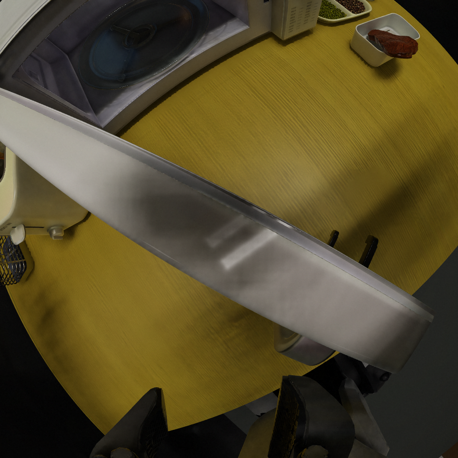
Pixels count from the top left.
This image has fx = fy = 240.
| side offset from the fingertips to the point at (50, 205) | Left 23.5 cm. |
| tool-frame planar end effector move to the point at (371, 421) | Right 21.2 cm / down 21.5 cm. |
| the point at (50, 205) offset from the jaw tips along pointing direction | 17.1 cm. |
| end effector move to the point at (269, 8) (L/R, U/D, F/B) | Right 6.5 cm / up 38.8 cm / forward 19.4 cm. |
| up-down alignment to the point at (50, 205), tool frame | Up 9.2 cm. |
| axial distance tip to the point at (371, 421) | 10.0 cm. |
